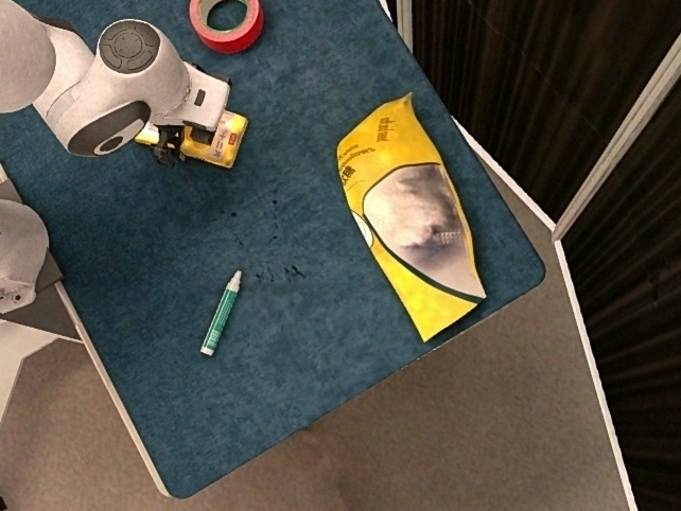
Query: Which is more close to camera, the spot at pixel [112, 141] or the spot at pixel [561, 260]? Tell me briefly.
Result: It looks like the spot at pixel [112, 141] is nearer.
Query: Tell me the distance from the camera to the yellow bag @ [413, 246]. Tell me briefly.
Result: That's 144 cm.
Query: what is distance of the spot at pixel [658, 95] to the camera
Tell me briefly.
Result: Estimated at 124 cm.
